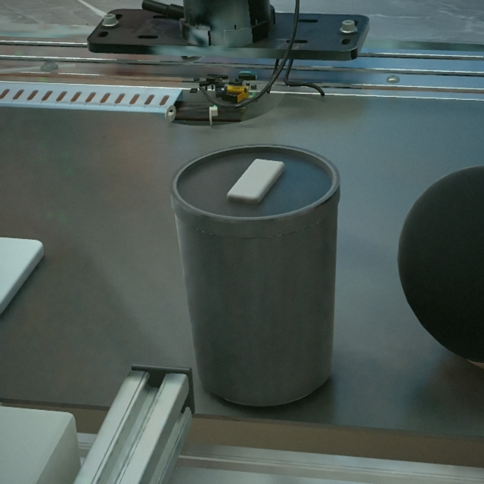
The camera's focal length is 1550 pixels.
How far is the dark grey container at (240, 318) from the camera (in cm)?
76.6
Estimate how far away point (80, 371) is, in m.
0.802
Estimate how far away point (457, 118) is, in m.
1.052
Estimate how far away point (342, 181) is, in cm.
97.7
